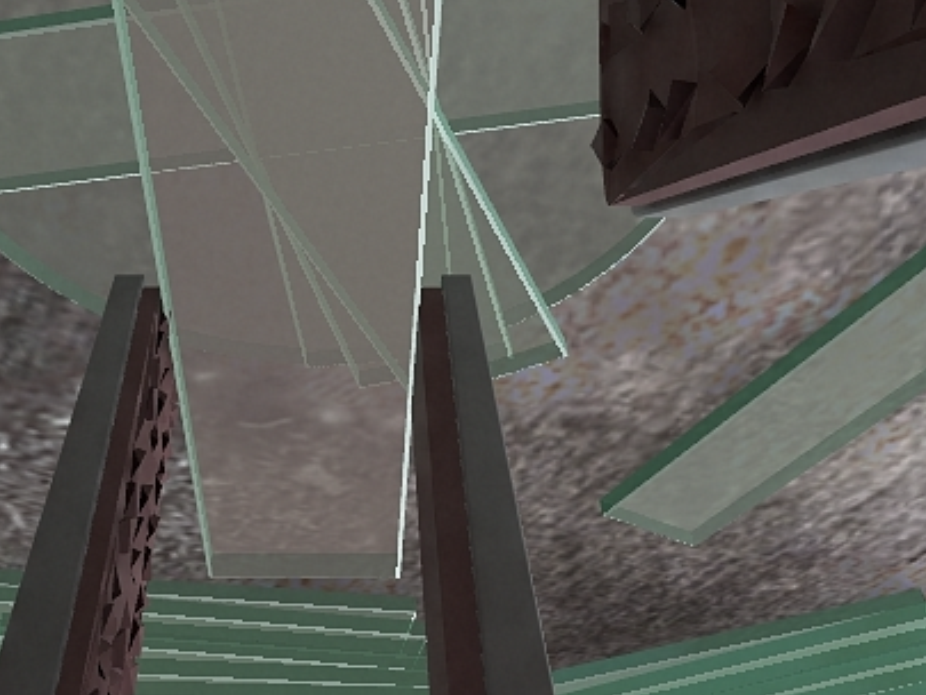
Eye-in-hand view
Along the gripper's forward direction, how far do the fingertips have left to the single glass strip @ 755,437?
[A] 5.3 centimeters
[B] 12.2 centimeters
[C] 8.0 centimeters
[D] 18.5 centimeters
A
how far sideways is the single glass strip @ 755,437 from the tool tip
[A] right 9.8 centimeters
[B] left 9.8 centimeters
A
